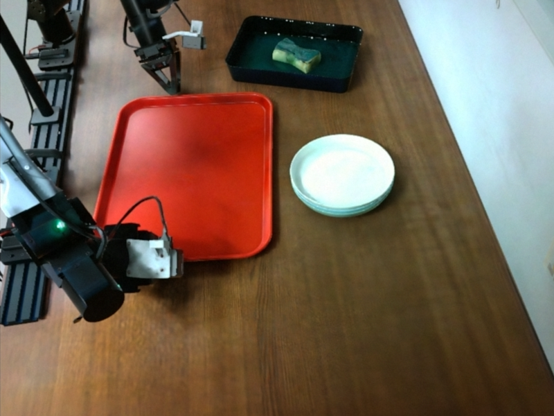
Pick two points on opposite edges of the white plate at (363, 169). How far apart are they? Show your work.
Physical span ≈ 18.5 cm
Opposite edges: (290, 172), (394, 172)
Apparent span = 394 - 290 = 104 px
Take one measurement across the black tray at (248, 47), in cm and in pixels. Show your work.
Physical span ≈ 26.6 cm
Opposite edges: (231, 46), (355, 60)
Apparent span = √((355 - 231)² + (60 - 46)²) = 125 px
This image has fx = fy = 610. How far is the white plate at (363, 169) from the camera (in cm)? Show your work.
Distance from the camera = focal length · physical span / apparent span = 610 · 18.5 / 104 = 108.5 cm
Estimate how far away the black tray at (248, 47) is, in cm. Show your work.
Distance from the camera = focal length · physical span / apparent span = 610 · 26.6 / 125 = 129.8 cm
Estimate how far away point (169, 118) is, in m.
1.217
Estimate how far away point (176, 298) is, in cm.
96.4
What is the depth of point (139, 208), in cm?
107.4
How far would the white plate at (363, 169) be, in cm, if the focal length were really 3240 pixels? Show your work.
Distance from the camera = focal length · physical span / apparent span = 3240 · 18.5 / 104 = 576.3 cm
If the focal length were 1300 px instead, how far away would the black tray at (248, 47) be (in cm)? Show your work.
Distance from the camera = focal length · physical span / apparent span = 1300 · 26.6 / 125 = 276.6 cm
